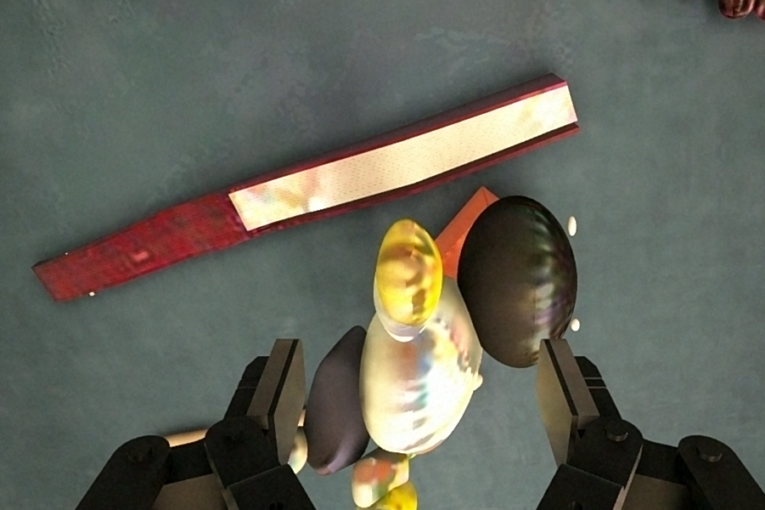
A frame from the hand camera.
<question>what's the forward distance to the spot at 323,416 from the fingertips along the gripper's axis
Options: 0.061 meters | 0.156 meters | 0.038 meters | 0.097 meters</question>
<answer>0.038 meters</answer>
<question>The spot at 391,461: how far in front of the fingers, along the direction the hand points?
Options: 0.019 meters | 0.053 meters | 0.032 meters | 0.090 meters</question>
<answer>0.053 meters</answer>
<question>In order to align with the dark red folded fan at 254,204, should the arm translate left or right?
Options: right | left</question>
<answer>left</answer>
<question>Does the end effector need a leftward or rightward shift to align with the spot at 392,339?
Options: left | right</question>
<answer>left</answer>
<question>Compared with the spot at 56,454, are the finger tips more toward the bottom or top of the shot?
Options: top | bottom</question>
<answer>top</answer>
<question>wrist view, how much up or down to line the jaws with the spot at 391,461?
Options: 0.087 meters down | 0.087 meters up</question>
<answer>0.087 meters down</answer>
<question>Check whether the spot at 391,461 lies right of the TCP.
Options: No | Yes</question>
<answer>No</answer>
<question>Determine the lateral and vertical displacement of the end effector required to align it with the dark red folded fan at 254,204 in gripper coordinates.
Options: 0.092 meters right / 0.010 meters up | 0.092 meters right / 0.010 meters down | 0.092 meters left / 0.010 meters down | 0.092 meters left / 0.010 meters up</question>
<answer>0.092 meters left / 0.010 meters down</answer>
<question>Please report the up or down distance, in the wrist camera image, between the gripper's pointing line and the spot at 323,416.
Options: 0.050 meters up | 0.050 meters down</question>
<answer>0.050 meters down</answer>
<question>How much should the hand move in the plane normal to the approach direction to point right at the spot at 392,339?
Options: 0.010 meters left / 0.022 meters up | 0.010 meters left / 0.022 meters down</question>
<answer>0.010 meters left / 0.022 meters down</answer>
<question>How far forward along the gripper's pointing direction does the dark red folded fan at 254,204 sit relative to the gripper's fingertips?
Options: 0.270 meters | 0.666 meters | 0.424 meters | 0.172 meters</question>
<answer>0.172 meters</answer>
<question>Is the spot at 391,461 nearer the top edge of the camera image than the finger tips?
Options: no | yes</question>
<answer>no</answer>
